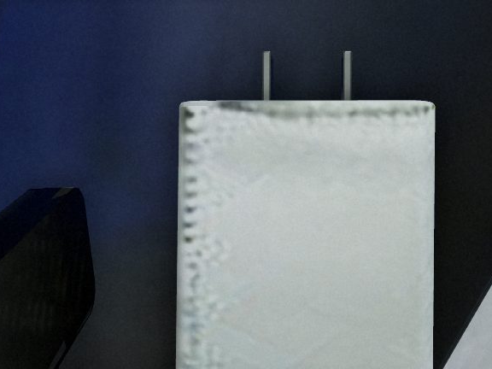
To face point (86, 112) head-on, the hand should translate 3.8cm to the left and 1.7cm up.
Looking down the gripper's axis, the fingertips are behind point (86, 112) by 1.2cm.
